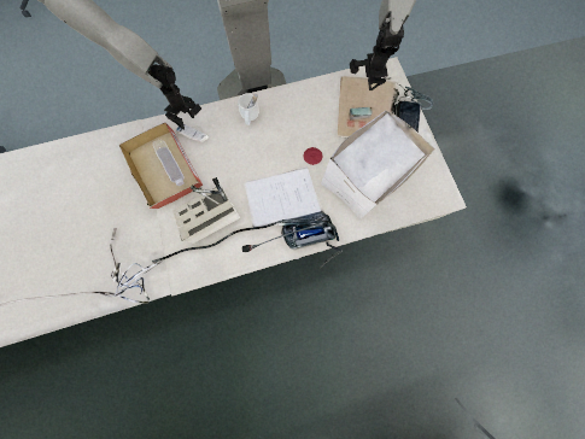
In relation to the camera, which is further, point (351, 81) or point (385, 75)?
point (351, 81)

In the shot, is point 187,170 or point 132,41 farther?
point 187,170

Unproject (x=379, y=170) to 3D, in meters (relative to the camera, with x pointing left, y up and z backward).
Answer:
(-0.323, 0.184, -0.900)

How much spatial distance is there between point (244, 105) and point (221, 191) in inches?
17.73

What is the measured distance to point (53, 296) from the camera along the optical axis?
948 mm

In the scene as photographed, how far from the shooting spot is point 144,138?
3.539ft

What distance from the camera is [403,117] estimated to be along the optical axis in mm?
1130

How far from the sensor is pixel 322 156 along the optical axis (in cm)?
111.6

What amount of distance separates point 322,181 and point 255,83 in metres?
0.699

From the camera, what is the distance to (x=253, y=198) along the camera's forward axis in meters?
1.062

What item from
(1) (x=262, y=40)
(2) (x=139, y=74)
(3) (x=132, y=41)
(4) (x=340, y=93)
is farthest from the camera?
(4) (x=340, y=93)

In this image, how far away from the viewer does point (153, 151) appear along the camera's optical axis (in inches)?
43.48

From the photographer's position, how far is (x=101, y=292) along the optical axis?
0.955 metres

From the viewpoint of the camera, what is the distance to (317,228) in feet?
3.278

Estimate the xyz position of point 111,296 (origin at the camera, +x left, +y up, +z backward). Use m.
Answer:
(0.713, -0.299, -0.951)

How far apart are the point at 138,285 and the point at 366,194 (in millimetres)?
958

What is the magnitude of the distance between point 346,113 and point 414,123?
31.3 centimetres
